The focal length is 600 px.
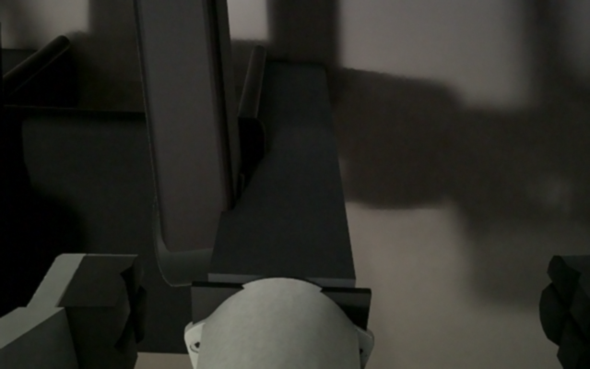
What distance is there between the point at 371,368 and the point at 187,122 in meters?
1.13

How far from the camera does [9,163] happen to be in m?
0.78

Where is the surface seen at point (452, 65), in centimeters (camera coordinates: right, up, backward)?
(31.0, 23.4, -117.5)

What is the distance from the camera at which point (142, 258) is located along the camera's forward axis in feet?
2.78

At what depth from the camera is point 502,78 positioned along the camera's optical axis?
1.19m

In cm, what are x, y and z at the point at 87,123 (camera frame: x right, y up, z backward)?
(-26.4, 7.8, -75.5)

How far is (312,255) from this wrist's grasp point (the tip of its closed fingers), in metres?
0.48

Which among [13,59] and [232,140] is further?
[13,59]

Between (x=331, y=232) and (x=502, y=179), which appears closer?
(x=331, y=232)

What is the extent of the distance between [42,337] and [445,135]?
1.21m

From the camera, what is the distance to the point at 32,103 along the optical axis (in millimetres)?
1006

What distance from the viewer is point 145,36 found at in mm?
586

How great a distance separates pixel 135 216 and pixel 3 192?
166 millimetres

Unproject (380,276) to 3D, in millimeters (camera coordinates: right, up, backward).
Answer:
(203, -219, -1419)

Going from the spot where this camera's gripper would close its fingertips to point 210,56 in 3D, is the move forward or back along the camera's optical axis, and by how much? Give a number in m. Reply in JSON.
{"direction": "forward", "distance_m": 0.476}

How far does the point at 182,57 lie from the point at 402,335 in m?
1.11

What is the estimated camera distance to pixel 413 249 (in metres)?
1.38

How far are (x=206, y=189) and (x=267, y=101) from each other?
1.173 feet

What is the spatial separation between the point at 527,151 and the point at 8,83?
3.283 feet

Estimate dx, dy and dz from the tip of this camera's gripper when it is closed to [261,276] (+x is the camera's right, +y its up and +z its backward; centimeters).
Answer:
(-4.2, -6.8, -44.5)

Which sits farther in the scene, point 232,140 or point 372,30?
point 372,30

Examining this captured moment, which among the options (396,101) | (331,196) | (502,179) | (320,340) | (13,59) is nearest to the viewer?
(320,340)

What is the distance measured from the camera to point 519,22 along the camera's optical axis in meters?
1.14

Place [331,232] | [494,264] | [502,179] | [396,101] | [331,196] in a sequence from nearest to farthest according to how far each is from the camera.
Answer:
[331,232], [331,196], [396,101], [502,179], [494,264]

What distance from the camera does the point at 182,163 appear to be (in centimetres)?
63.9

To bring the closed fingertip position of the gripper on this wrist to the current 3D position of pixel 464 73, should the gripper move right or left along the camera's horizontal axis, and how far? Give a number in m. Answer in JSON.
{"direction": "right", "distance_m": 0.326}

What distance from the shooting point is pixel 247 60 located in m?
1.17
